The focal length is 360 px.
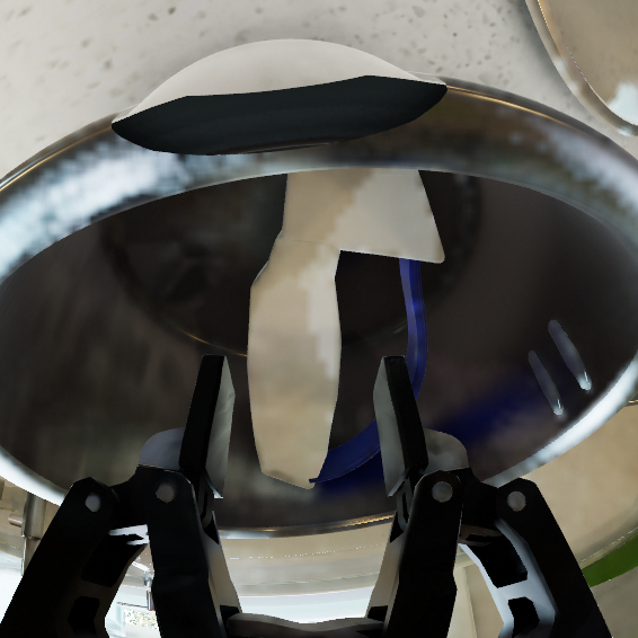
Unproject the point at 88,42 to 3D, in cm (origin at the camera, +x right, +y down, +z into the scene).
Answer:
(-7.3, -8.8, 7.2)

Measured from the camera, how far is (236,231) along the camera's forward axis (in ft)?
0.437

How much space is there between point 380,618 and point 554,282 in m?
0.105

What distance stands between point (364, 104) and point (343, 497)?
0.539ft

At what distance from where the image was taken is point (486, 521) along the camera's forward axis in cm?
7.0

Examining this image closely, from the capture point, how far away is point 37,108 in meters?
0.083

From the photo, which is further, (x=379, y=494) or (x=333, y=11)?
(x=379, y=494)

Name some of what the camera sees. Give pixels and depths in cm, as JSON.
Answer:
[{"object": "white utensil", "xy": [318, 231], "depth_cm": 10.0}]

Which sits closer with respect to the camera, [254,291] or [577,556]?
[254,291]

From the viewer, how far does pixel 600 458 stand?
0.251 meters

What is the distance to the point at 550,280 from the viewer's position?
0.305 ft

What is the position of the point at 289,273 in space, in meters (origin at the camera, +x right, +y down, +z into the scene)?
(-0.009, -0.014, 0.106)

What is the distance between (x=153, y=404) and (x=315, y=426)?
0.070 meters

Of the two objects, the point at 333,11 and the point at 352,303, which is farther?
the point at 352,303

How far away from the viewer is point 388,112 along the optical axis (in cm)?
1.7

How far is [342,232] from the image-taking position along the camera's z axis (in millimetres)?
100

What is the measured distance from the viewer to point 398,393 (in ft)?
0.308

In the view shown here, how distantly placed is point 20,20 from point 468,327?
0.700ft
